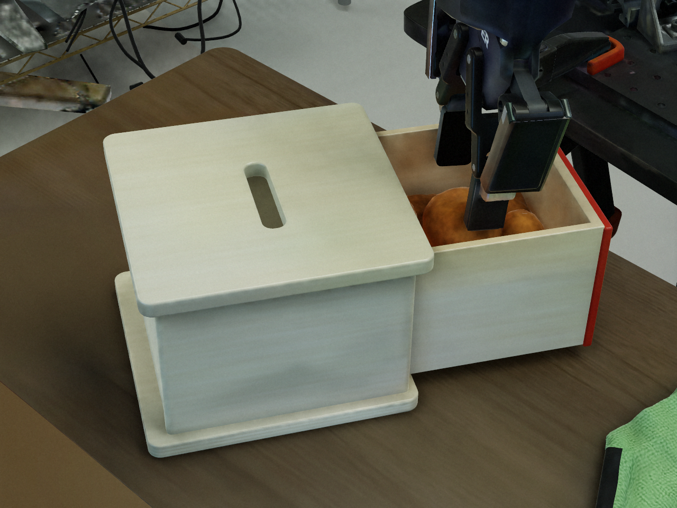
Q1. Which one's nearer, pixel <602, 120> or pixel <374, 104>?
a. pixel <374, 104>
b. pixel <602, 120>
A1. b. pixel <602, 120>

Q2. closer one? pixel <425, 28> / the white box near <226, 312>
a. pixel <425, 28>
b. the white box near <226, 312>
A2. b. the white box near <226, 312>

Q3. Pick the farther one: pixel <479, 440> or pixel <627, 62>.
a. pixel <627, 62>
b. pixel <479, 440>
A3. a. pixel <627, 62>

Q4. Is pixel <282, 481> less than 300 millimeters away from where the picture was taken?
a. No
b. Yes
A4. a. No

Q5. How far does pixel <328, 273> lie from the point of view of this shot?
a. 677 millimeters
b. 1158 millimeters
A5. a. 677 millimeters

